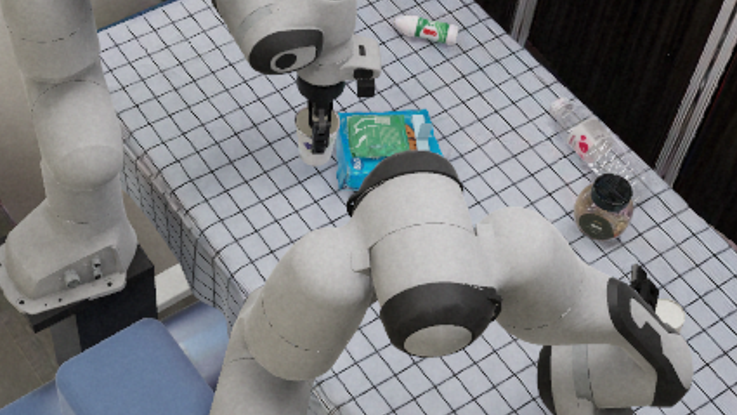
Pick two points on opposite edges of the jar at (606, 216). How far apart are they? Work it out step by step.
Actual span ≈ 9.0 cm
Endpoints: (574, 203), (627, 226)
Span in pixels = √((627 − 574)² + (226 − 203)²) = 58 px
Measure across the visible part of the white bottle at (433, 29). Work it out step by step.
Actual span ≈ 11.9 cm
Endpoints: (393, 21), (457, 35)
Span in pixels = √((457 − 393)² + (35 − 21)²) = 66 px
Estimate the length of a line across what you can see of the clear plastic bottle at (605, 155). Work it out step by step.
Actual span ≈ 20.8 cm
Endpoints: (561, 107), (643, 198)
Span in pixels = √((643 − 561)² + (198 − 107)²) = 122 px
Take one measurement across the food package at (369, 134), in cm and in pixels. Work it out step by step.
Actual span ≈ 9.5 cm
Endpoints: (348, 136), (405, 133)
Span in pixels = √((405 − 348)² + (136 − 133)²) = 57 px
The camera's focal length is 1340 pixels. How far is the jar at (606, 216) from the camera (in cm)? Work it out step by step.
Distance = focal length × actual span ÷ span in pixels = 1340 × 9.0 ÷ 58 = 207.9 cm
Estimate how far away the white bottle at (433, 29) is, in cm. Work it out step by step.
Distance = focal length × actual span ÷ span in pixels = 1340 × 11.9 ÷ 66 = 241.6 cm
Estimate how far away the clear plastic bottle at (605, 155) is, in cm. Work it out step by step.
Distance = focal length × actual span ÷ span in pixels = 1340 × 20.8 ÷ 122 = 228.5 cm
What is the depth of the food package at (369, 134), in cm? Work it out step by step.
Distance = focal length × actual span ÷ span in pixels = 1340 × 9.5 ÷ 57 = 223.3 cm
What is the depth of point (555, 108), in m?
2.289
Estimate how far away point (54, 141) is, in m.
1.747
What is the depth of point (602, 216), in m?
2.116
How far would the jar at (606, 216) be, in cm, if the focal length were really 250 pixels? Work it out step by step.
Distance = focal length × actual span ÷ span in pixels = 250 × 9.0 ÷ 58 = 38.8 cm
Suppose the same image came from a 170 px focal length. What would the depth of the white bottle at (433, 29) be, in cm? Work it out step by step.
Distance = focal length × actual span ÷ span in pixels = 170 × 11.9 ÷ 66 = 30.7 cm
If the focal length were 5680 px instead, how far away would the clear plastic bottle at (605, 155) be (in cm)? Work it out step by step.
Distance = focal length × actual span ÷ span in pixels = 5680 × 20.8 ÷ 122 = 968.4 cm
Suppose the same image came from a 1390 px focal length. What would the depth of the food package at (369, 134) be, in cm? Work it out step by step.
Distance = focal length × actual span ÷ span in pixels = 1390 × 9.5 ÷ 57 = 231.7 cm
